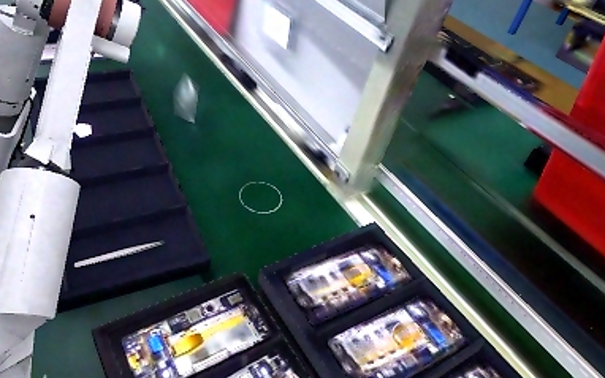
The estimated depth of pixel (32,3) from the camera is 345 mm.
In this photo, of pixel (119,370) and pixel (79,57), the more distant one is pixel (119,370).
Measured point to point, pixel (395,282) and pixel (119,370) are 341 mm apart.
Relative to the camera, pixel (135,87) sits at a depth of 848 mm.
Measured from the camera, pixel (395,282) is 602 mm away.
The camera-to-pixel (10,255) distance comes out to 280 mm.
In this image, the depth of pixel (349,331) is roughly 539 mm.
